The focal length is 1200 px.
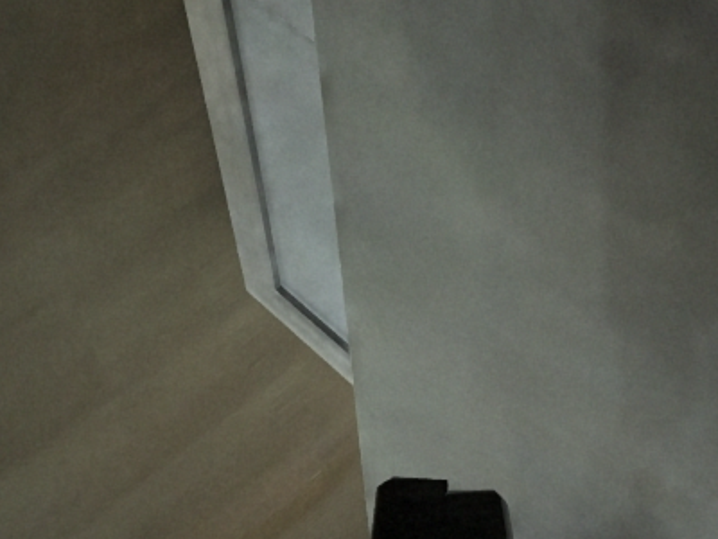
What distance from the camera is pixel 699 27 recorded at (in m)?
0.113

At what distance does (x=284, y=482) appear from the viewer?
1987mm

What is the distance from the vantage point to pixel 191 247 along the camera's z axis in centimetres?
141.9

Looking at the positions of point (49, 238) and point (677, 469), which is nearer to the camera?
point (677, 469)

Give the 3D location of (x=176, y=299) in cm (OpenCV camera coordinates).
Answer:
(-22.0, 3.6, 146.1)

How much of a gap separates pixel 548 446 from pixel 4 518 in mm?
1388

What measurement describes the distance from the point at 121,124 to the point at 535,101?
111.1 cm

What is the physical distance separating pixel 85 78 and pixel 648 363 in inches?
41.21

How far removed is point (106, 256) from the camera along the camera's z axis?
1319mm

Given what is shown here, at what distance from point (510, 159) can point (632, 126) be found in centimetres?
2.5

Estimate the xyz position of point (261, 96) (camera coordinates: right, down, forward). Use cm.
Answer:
(-8.2, -14.6, 101.3)

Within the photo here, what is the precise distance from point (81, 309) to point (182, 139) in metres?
0.224

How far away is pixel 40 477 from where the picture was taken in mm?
1478

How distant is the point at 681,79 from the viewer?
0.119 m

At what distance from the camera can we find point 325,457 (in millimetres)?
2046

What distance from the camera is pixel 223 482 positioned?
183.1 cm

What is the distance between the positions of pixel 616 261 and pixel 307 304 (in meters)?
1.086

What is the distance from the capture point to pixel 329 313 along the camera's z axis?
1198 mm

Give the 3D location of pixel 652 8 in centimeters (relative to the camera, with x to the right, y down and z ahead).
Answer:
(2.9, -2.6, 11.6)
